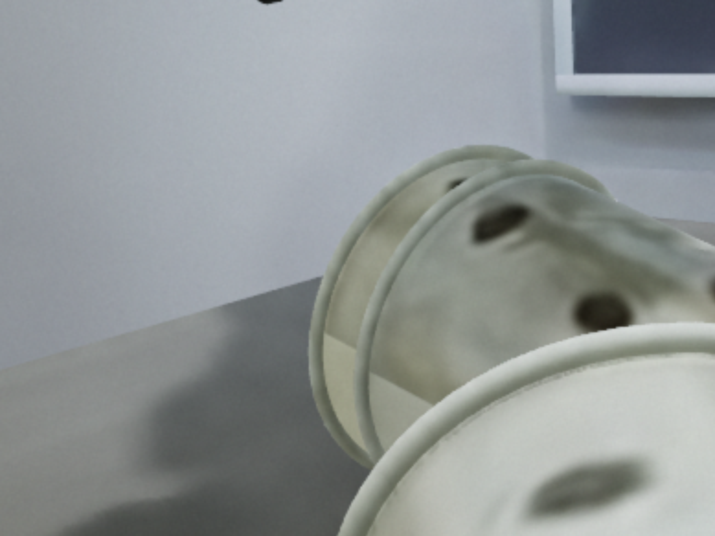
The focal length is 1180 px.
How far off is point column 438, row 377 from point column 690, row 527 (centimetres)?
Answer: 12.1 centimeters.
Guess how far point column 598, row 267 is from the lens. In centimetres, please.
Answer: 20.8 centimeters.
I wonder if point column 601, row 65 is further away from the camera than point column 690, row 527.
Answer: Yes.
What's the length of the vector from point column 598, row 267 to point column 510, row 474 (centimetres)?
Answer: 10.0 centimeters.
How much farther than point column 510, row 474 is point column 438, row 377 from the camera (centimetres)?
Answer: 10.4 centimeters.
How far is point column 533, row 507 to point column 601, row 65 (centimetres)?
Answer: 101.0 centimeters.
